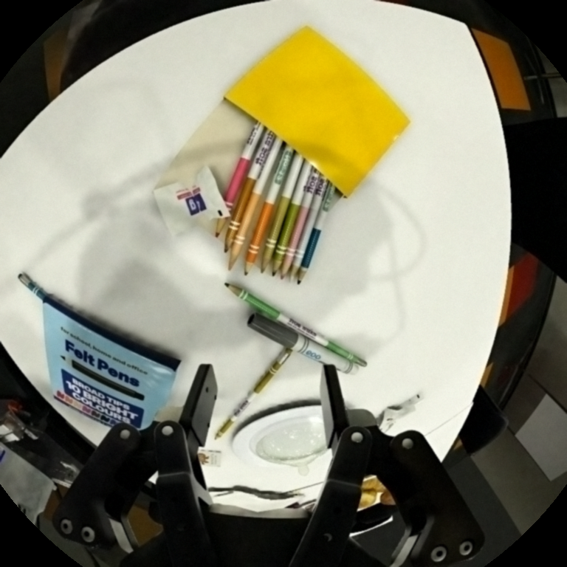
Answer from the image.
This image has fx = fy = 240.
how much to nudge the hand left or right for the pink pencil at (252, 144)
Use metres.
left: 0.013 metres
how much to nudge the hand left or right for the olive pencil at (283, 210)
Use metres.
right: 0.008 metres
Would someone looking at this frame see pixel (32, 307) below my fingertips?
no
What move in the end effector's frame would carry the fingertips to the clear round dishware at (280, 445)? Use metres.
right: 0.004 metres / down: 0.211 metres / forward: 0.063 metres
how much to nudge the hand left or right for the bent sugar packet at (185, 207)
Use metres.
left: 0.062 metres
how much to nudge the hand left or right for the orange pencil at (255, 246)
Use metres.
left: 0.012 metres
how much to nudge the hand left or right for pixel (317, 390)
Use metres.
right: 0.048 metres
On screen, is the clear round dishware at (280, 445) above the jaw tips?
no
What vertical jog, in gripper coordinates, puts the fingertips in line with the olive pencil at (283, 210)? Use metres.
up: 0.071 metres
